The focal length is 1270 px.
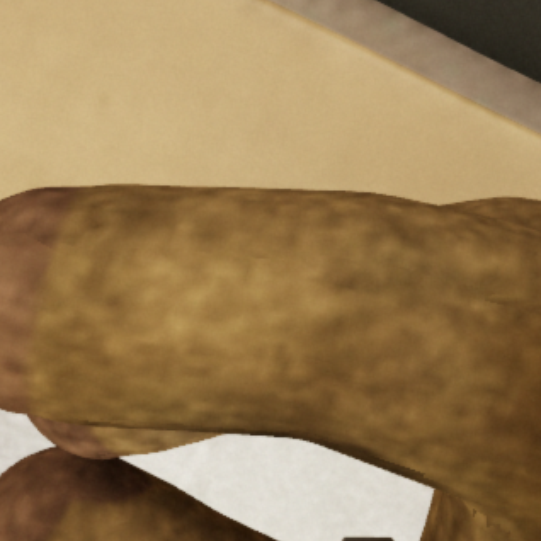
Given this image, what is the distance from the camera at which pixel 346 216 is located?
0.136 meters

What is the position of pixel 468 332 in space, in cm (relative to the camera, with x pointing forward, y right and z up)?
(13.0, 2.0, -0.6)

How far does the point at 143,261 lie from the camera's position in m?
0.134

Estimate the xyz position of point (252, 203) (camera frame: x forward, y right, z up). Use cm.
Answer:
(13.8, -0.2, 0.7)

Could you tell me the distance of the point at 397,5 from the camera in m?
0.530

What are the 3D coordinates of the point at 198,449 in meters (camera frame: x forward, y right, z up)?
(0.287, -0.016, -0.040)

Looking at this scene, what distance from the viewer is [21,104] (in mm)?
290

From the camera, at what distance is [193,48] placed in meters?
0.283

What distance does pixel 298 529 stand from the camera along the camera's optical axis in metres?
0.285

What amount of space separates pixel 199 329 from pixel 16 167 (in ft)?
0.563

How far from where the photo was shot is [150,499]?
179 millimetres

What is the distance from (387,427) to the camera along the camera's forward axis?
13.3 cm

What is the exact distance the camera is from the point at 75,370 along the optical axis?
135 mm
